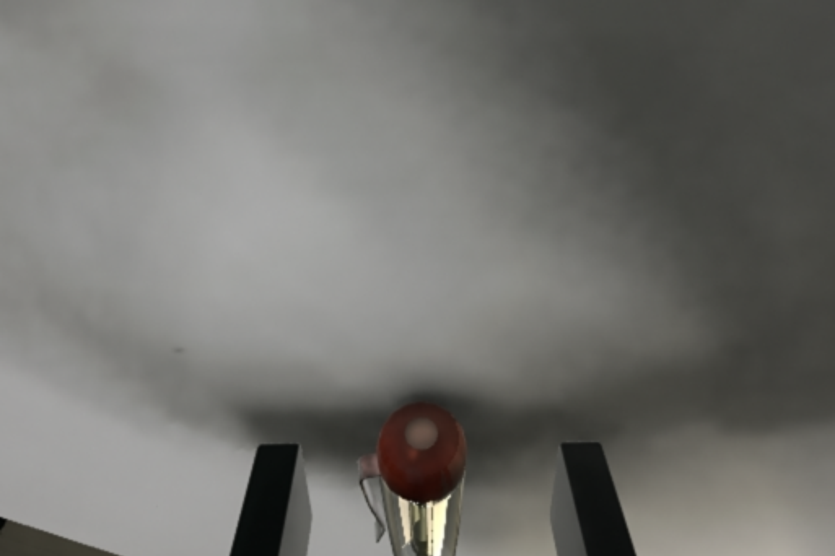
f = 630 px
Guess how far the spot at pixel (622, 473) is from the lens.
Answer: It's 13.6 cm away.
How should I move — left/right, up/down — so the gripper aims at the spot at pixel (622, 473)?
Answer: It needs 4.1 cm right and 1.9 cm down.
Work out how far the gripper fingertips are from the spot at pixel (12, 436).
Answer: Distance is 8.2 cm.
